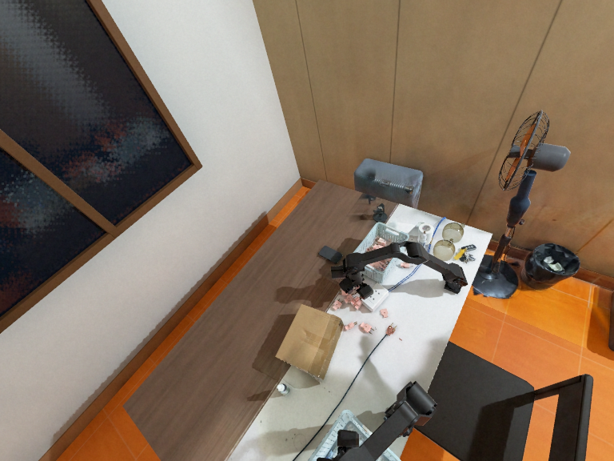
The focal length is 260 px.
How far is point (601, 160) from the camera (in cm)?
130.4
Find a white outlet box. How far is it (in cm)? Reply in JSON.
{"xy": [382, 291], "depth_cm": 126.0}
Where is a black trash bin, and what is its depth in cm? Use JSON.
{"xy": [537, 274], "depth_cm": 172.3}
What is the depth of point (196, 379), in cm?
123.1
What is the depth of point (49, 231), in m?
1.308
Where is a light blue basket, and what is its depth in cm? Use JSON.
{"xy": [372, 238], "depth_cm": 141.3}
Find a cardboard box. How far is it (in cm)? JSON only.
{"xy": [307, 343], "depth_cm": 113.1}
